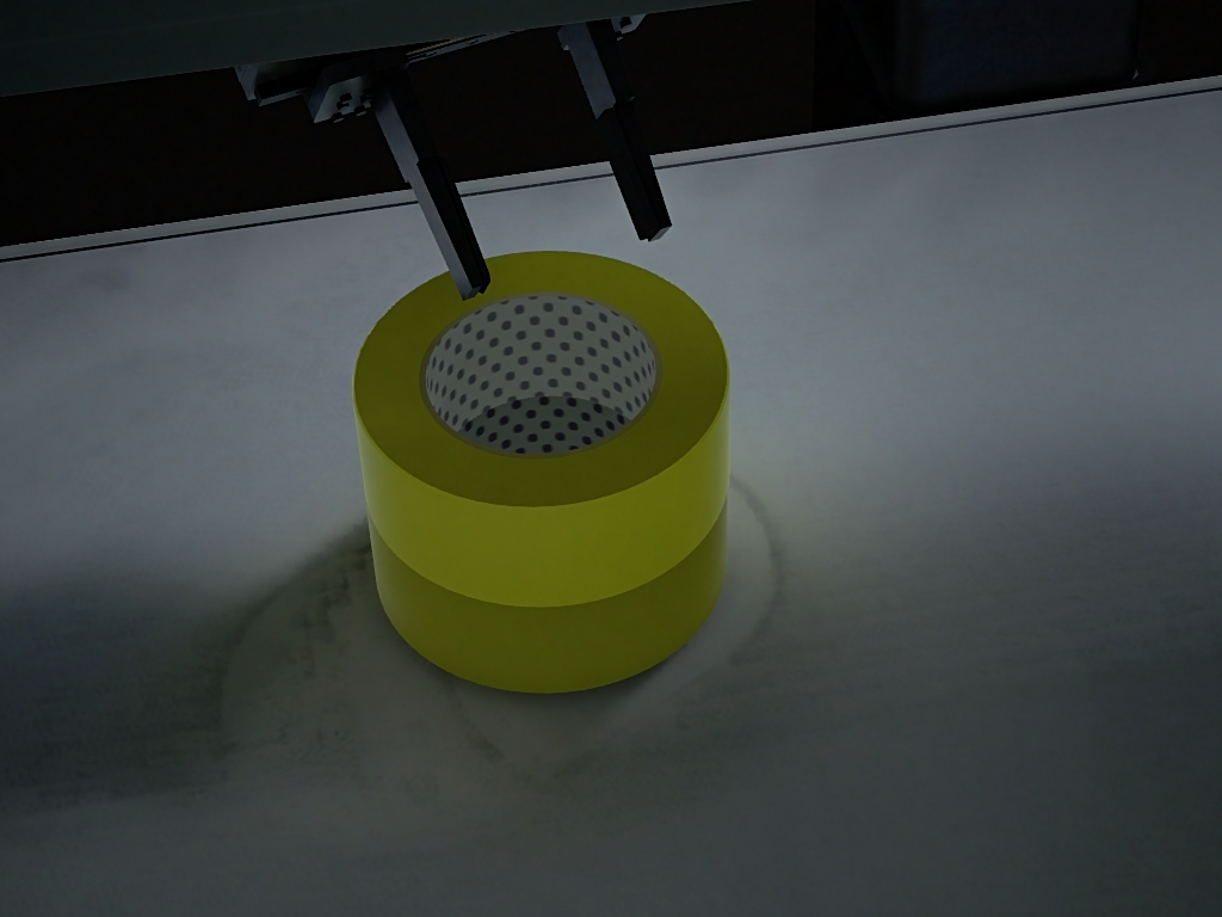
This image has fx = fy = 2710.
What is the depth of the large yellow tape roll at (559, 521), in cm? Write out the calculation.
Actual size ≈ 12.1 cm
Edges: (357, 429), (730, 429)
Size in pixels = 730 − 357 = 373 px
Distance = focal length × actual size ÷ size in pixels = 2710 × 12.1 ÷ 373 = 87.9 cm
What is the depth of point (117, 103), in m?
2.718
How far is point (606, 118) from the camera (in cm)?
87.8
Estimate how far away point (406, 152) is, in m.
0.862
